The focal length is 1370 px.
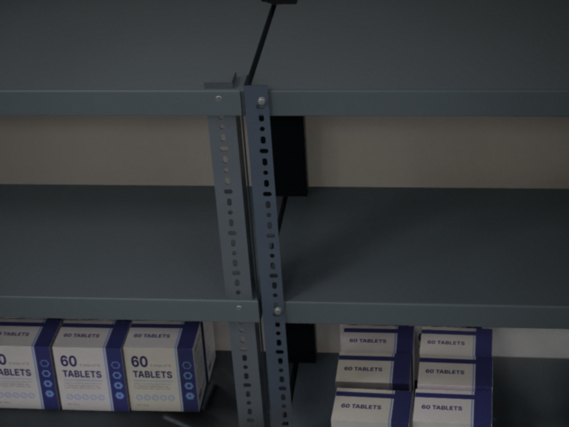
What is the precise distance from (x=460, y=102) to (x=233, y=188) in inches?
15.32

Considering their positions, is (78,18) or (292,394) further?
(292,394)

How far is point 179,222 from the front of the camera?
99.93 inches

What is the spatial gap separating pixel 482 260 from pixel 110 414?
31.84 inches

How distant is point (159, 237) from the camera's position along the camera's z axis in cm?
249.4

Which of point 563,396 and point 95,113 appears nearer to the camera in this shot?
point 95,113

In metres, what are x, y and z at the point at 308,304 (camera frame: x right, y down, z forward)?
(0.040, 0.151, 2.285)

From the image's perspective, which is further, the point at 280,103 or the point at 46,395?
the point at 46,395

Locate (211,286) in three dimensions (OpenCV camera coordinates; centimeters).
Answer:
(-12.3, 12.3, 234.1)

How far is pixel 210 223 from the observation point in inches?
99.48

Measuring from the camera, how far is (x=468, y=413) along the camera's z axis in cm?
241.1

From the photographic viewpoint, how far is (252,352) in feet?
7.710

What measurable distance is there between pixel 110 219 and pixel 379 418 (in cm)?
62.0

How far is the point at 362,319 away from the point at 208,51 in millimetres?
510

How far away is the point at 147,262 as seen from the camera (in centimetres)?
241.8

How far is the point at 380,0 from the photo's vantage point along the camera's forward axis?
240.4 centimetres

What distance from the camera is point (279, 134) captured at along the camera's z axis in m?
2.540
